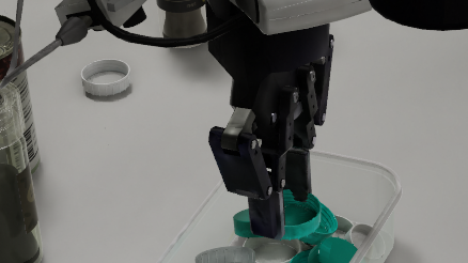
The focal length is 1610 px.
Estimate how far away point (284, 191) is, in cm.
103.8
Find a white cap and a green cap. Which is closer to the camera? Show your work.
White cap: at (117, 80), depth ≈ 130.7 cm
Green cap: at (305, 226), depth ≈ 100.8 cm
Comparison: 100.8 < 130.7
Closer: green cap
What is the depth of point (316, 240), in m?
1.077
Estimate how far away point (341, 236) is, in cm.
110.8
